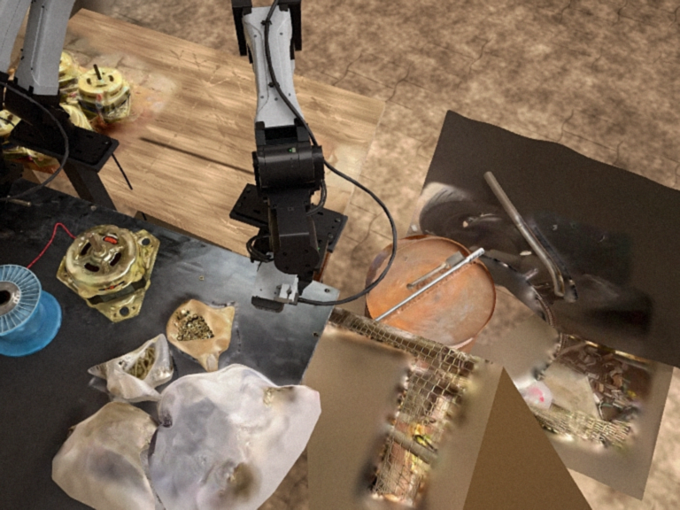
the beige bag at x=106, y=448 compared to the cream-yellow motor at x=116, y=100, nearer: The beige bag
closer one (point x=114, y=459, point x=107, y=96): Point x=114, y=459
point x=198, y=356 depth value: 1008 mm
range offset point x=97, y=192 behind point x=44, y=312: 346 mm
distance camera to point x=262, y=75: 777 mm
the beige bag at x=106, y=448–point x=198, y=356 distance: 192 mm
